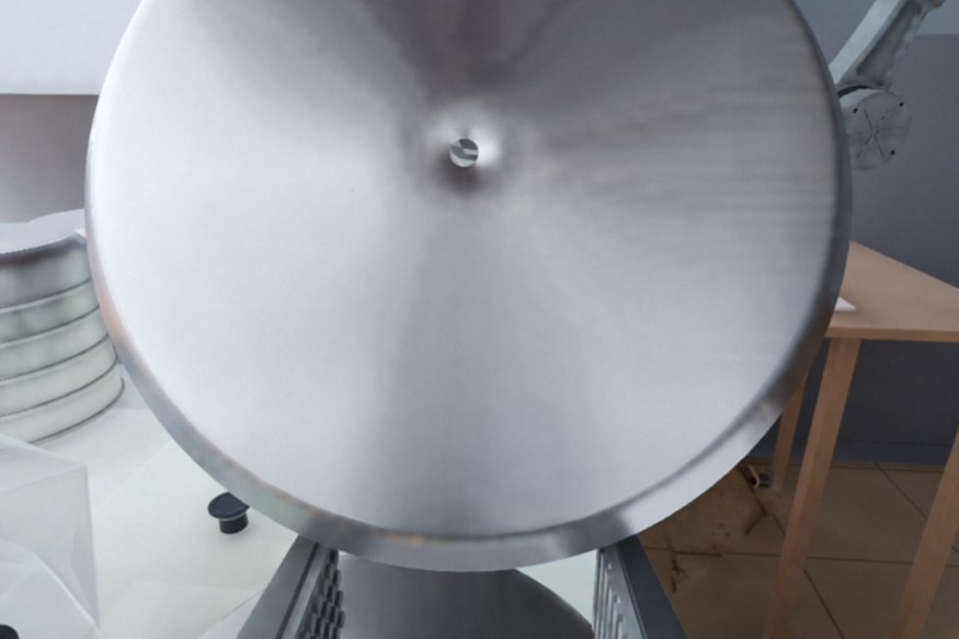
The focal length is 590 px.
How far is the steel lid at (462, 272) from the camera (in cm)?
10.4
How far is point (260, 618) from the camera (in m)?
0.096
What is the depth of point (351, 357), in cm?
10.2
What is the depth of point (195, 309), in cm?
10.3
